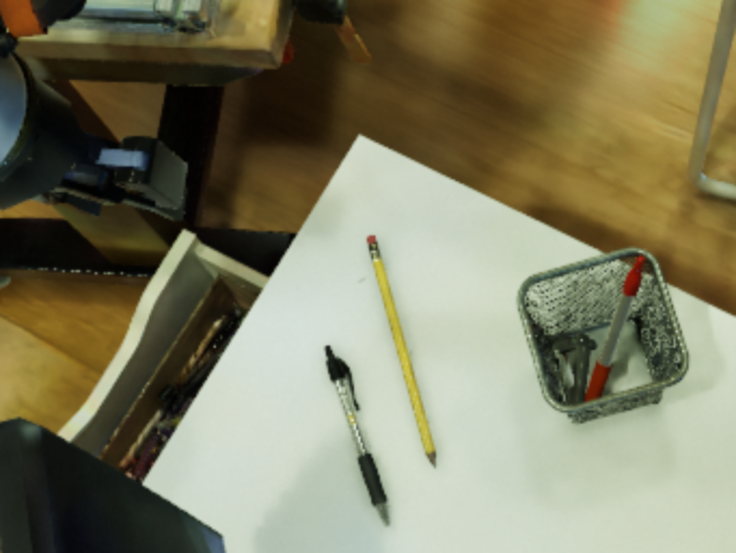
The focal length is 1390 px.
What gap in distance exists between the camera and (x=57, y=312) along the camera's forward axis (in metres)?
1.924

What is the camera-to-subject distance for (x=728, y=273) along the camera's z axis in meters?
1.774

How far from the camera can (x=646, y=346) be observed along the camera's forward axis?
100.4 cm

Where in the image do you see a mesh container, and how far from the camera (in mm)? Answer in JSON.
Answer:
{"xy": [624, 381], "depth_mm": 1006}

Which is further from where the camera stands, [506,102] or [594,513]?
[506,102]

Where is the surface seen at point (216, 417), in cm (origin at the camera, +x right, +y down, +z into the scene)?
(-11.3, 10.6, 105.5)

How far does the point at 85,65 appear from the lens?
118.2 centimetres

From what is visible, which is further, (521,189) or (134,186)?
(521,189)

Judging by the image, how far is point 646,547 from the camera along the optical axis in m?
0.967

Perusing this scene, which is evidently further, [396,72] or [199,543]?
[396,72]

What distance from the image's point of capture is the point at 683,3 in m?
1.912

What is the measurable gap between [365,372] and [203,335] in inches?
17.04

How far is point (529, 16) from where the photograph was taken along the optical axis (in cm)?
194.7

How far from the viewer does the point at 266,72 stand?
6.530 ft

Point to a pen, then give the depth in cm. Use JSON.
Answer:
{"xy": [372, 478], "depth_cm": 100.6}

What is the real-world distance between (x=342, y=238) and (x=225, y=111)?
3.074 feet

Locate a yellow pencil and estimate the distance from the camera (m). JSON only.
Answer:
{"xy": [417, 398], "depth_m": 1.024}

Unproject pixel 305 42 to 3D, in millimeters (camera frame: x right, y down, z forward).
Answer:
(-89, -334, 1996)

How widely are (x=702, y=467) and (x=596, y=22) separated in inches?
42.11

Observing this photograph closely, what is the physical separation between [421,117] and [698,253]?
425 mm
